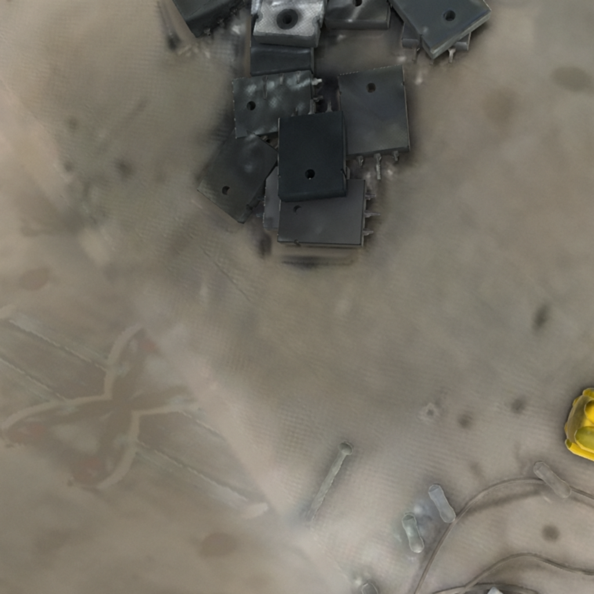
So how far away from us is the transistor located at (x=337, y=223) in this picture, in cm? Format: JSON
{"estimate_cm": 17.8}

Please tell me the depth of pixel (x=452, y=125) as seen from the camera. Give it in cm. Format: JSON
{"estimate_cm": 18.0}

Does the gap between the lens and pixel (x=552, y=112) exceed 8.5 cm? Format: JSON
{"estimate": true}

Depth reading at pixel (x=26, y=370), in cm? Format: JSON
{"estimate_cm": 21.0}

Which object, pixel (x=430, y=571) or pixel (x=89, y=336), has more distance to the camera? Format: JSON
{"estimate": "pixel (x=89, y=336)"}

